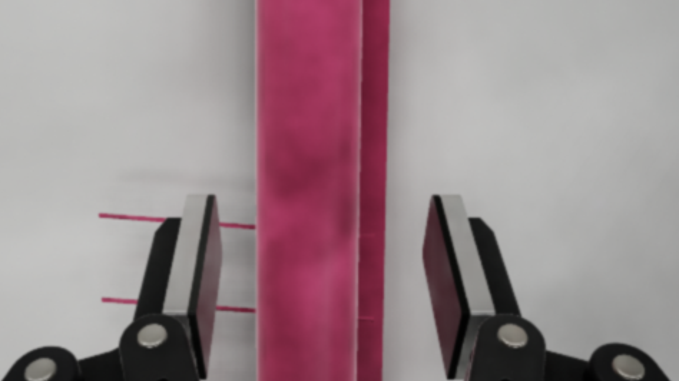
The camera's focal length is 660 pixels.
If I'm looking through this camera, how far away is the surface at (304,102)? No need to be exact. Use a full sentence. Seen from the camera, the surface at (304,102) lies at a depth of 7 inches.
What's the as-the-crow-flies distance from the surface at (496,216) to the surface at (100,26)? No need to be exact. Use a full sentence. The estimated distance from the surface at (100,26) to the surface at (496,216) is 5 inches.
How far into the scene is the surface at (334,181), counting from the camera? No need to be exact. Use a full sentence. The surface at (334,181) lies at roughly 7 inches from the camera.
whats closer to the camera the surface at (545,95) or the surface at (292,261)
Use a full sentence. Of the surface at (545,95) and the surface at (292,261), the lower depth value goes to the surface at (292,261).
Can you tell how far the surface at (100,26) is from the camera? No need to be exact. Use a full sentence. From the viewpoint of this photo, the surface at (100,26) is 8 inches away.
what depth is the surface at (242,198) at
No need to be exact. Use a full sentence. In this image, the depth of the surface at (242,198) is roughly 8 inches.
